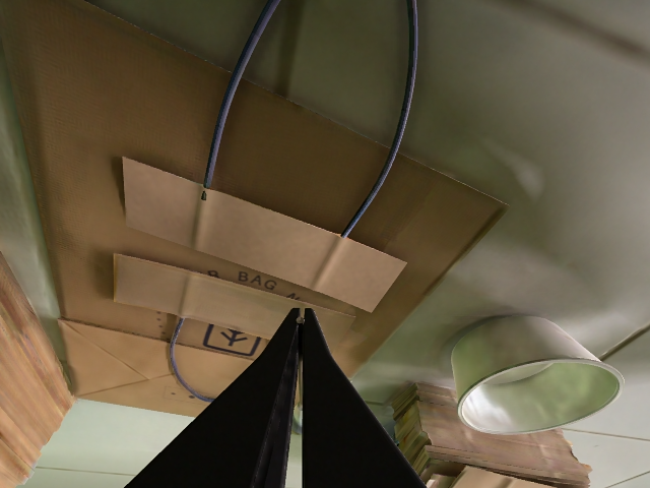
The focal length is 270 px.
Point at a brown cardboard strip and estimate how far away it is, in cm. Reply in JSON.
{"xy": [143, 278], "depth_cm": 17.0}
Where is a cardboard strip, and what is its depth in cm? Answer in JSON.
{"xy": [349, 271], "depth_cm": 17.0}
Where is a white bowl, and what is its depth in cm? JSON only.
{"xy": [523, 376], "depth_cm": 24.2}
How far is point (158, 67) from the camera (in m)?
0.114
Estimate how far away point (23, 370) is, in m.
0.204
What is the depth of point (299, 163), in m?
0.138
